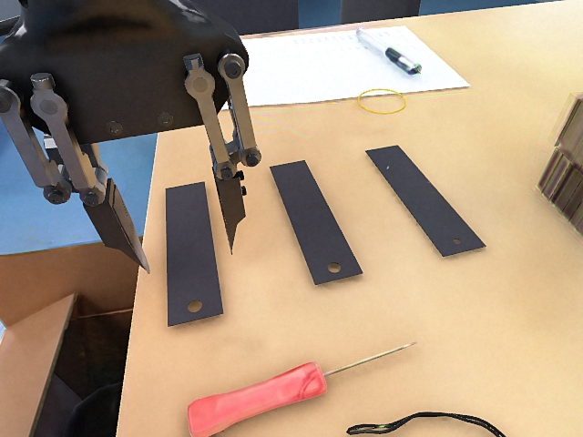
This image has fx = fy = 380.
the depth at the black tag near [195, 251]?
Roughly 24.9 cm.

the depth at the black string near [404, 421]?
Roughly 17.1 cm.

the depth at the pen near [413, 66]?
Roughly 42.5 cm.

the depth at the spot at pixel [36, 273]?
Roughly 63.0 cm.

the depth at the spot at pixel [84, 46]?
Roughly 12.7 cm.

the depth at the spot at pixel [360, 232]?
Roughly 26.2 cm.

distance from camera to the spot at pixel [311, 429]?
Roughly 17.3 cm.

